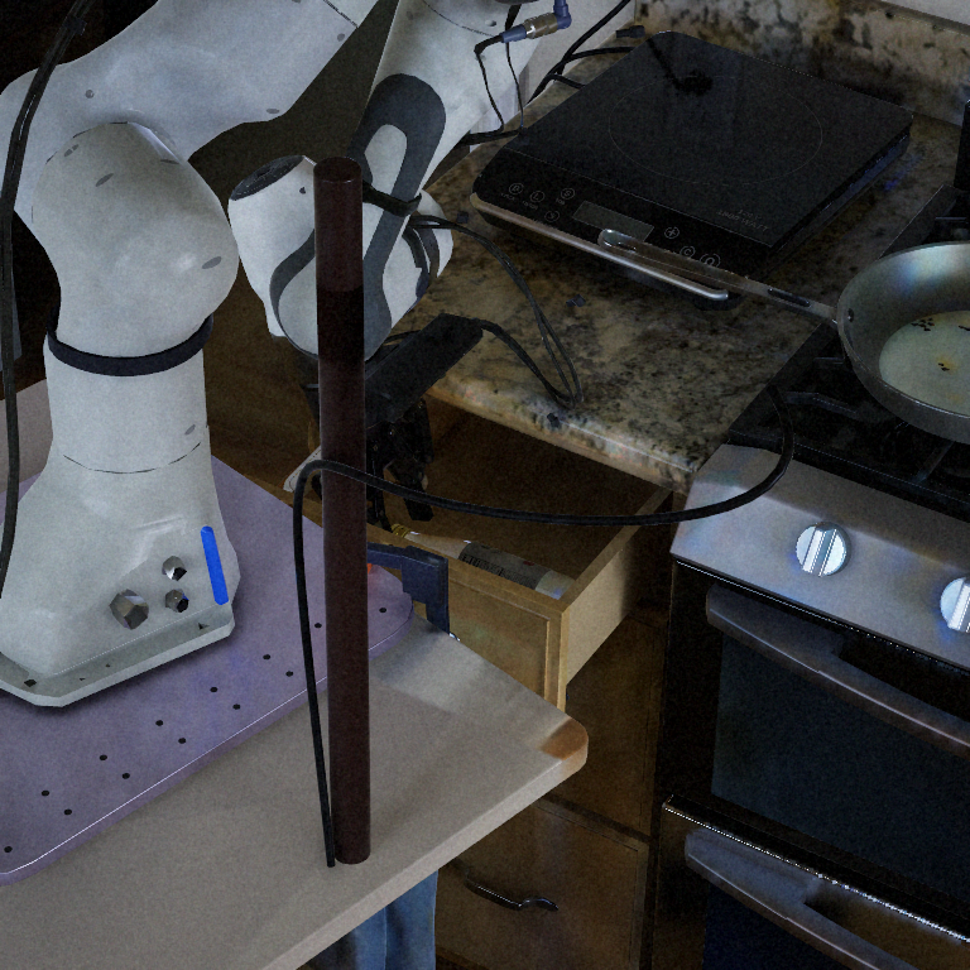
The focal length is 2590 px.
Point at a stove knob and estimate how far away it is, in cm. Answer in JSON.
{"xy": [827, 546], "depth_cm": 205.4}
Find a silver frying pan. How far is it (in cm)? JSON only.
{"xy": [907, 359], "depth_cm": 221.8}
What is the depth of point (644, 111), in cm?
247.9
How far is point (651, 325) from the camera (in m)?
2.310
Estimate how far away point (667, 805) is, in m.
2.321
